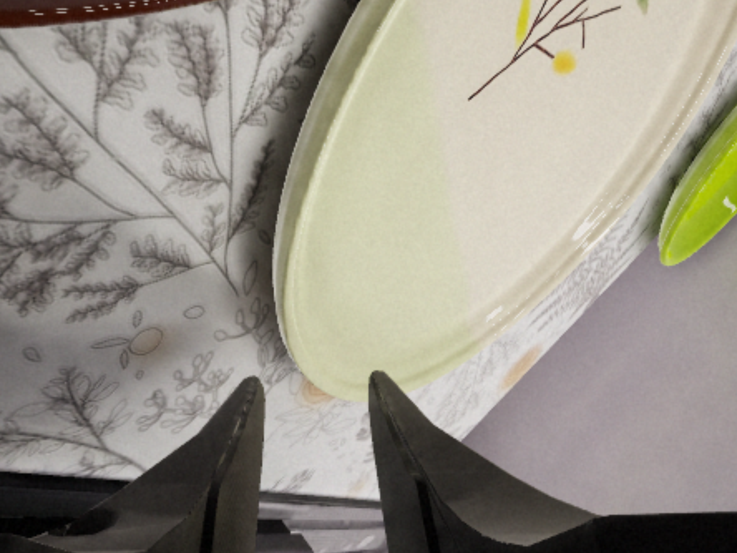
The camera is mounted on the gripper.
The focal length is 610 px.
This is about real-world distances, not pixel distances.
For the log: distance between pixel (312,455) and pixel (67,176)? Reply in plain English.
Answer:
The actual distance between pixel (312,455) and pixel (67,176) is close to 19.2 centimetres.
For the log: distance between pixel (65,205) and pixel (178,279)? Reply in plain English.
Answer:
The actual distance between pixel (65,205) and pixel (178,279) is close to 3.8 centimetres.
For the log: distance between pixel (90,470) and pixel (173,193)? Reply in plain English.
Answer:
The actual distance between pixel (90,470) and pixel (173,193) is close to 8.9 centimetres.
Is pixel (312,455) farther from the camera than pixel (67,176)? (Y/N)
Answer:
Y
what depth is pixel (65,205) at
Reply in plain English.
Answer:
Pixel (65,205) is at a depth of 10.8 centimetres.
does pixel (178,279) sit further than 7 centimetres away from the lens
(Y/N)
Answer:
Y
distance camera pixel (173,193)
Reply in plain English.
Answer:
Relative to the camera, pixel (173,193) sits at a depth of 12.4 centimetres.
